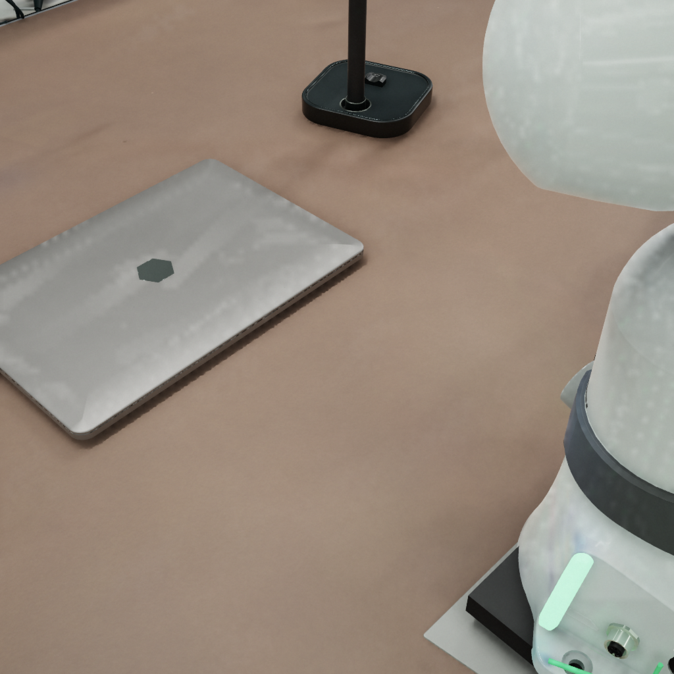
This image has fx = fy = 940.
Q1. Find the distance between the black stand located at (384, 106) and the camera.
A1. About 0.993 meters.

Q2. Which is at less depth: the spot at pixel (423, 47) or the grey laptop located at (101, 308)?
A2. Looks like the grey laptop located at (101, 308).

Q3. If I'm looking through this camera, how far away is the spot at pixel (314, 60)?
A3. That's 1.111 meters.

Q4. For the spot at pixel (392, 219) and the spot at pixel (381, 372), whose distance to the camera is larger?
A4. It's the spot at pixel (392, 219).

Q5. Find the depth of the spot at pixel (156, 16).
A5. 1.197 meters.

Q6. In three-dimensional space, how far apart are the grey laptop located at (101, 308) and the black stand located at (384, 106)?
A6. Somewhere around 0.402 meters.

